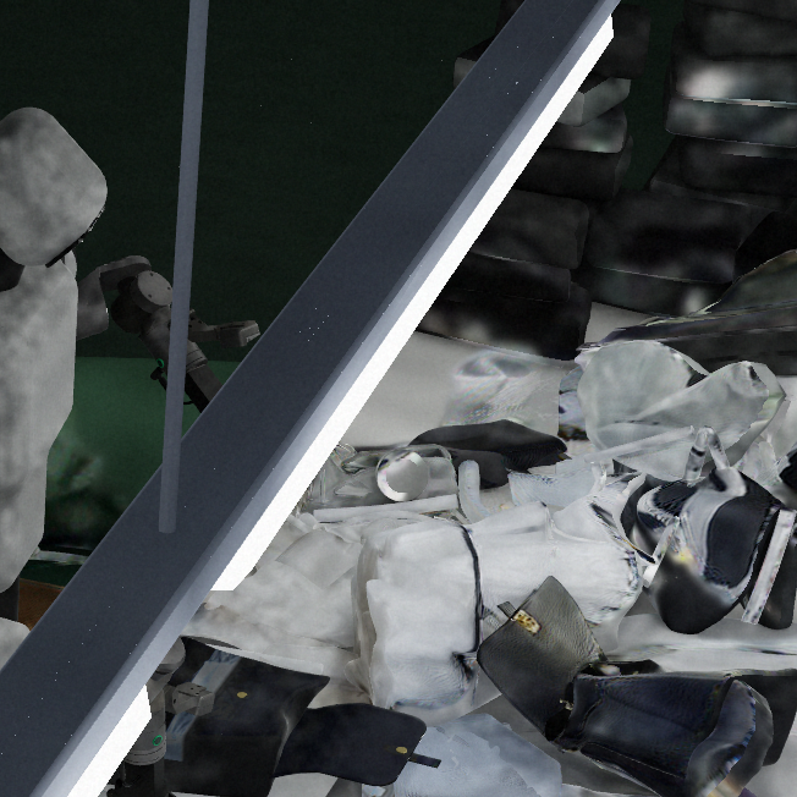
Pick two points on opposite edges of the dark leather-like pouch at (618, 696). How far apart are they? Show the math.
Physical size ≈ 40.4 cm
Edge pixels: (481, 641), (777, 760)
Size in pixels = √((777 - 481)² + (760 - 641)²) = 319 px
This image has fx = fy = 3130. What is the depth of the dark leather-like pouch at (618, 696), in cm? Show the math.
Distance = focal length × physical size / size in pixels = 3130 × 40.4 / 319 = 396.4 cm
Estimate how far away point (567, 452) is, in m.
4.862
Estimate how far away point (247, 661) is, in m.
4.050
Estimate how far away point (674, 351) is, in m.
4.389
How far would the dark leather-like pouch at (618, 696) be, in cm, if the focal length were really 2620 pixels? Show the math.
Distance = focal length × physical size / size in pixels = 2620 × 40.4 / 319 = 331.8 cm
